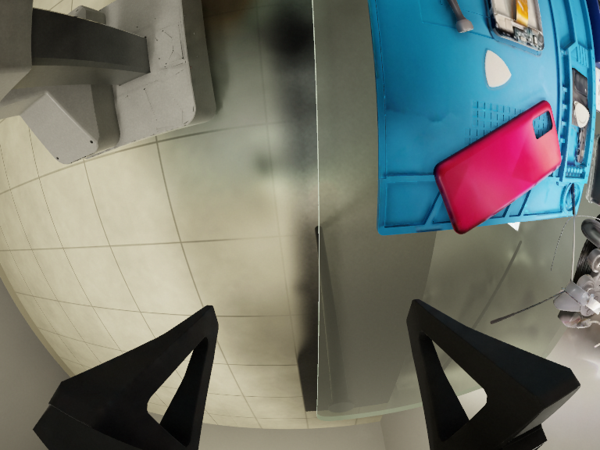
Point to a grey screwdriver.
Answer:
(459, 25)

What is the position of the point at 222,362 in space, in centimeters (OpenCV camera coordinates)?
(-49.7, 88.1, 145.7)

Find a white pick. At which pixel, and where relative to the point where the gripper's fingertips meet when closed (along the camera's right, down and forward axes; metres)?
(502, 73), offset (0.174, -0.174, 0.044)

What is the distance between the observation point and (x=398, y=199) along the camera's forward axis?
208 mm

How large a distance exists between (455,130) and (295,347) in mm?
1425

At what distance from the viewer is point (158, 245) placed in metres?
1.089

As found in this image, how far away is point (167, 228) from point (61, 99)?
2.375 feet

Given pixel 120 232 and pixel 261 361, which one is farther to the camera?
pixel 261 361

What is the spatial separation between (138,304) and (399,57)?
5.256ft

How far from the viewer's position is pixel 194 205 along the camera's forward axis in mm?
1007

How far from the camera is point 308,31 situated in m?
0.730

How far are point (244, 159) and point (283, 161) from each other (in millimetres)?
143

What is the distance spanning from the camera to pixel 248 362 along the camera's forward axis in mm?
1442

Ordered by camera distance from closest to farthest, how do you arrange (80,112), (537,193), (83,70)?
(537,193), (83,70), (80,112)

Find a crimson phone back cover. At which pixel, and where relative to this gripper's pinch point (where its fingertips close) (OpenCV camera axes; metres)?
(515, 163), offset (0.195, -0.098, 0.071)

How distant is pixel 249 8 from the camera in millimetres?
685

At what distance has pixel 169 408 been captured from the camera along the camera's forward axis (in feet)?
0.253

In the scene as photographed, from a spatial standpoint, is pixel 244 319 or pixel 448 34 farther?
pixel 244 319

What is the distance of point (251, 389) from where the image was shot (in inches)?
62.96

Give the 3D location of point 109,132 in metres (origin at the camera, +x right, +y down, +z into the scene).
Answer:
(-0.558, -0.272, 0.590)
